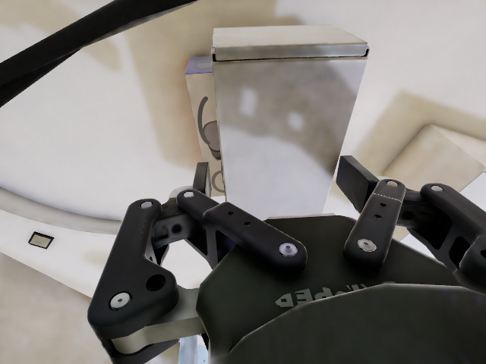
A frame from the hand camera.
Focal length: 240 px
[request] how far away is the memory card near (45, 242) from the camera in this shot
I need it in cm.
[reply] approximately 33.2 cm
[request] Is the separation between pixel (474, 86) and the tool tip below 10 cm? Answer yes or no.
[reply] no
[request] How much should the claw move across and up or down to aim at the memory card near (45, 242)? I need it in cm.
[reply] left: 28.7 cm and down: 16.2 cm
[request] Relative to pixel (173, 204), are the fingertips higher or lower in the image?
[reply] higher
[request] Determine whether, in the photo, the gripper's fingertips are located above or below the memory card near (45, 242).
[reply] above
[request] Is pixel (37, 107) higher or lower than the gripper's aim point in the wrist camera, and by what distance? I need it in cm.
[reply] up: 2.7 cm
